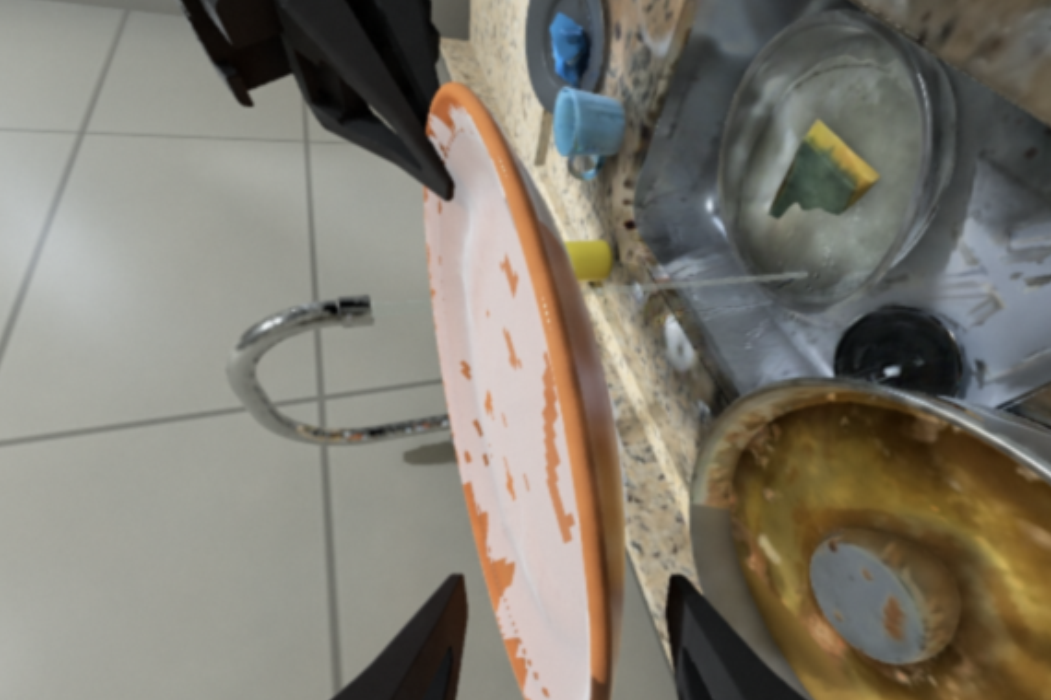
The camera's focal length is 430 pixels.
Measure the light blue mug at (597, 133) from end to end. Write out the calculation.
Real span ≈ 10.0 cm
Opposite edges: (553, 133), (625, 133)
Apparent span = 625 − 553 = 72 px
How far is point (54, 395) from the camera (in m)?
0.48
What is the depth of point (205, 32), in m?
0.17
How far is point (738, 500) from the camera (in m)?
0.38
